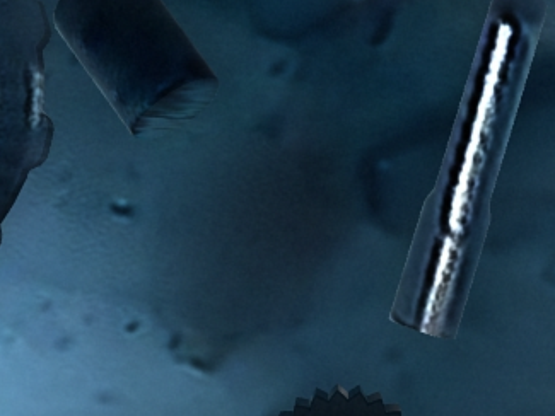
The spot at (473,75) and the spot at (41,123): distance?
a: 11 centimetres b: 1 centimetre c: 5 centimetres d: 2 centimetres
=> a
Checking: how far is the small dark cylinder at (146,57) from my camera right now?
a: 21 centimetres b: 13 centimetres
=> b
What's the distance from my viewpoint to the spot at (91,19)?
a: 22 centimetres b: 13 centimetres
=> b
